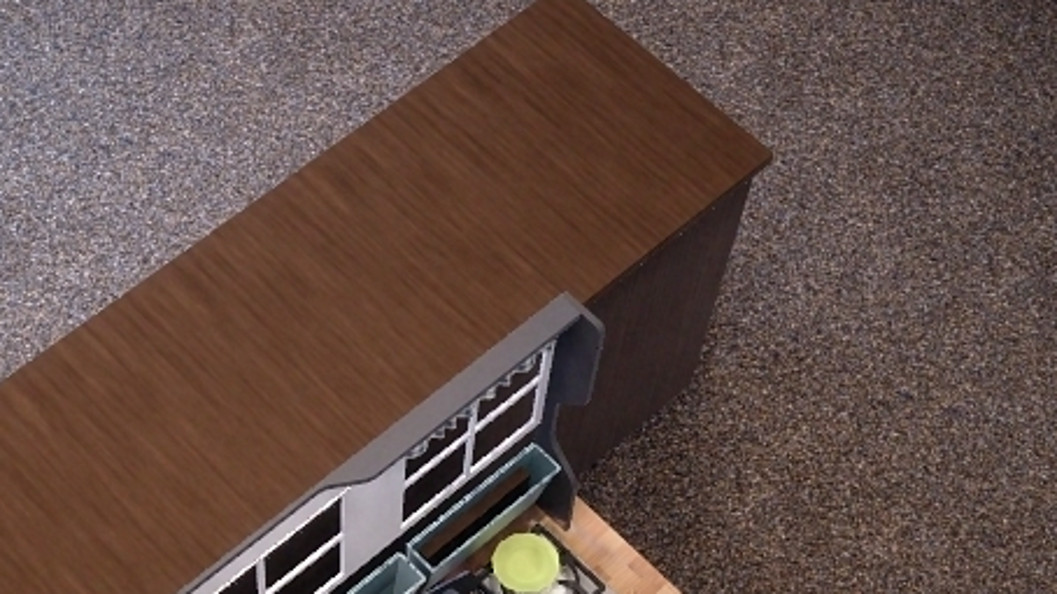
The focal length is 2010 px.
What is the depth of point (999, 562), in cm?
352.3
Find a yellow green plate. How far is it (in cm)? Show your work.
Location: (518, 557)
Endpoints: (494, 563), (558, 563)
Apparent span = 558 − 494 = 64 px
Physical span ≈ 9.3 cm
Distance from the camera = focal length × physical span ÷ apparent span = 2010 × 9.3 ÷ 64 = 292.1 cm
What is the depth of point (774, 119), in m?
3.968
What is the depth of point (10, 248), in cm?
381.6
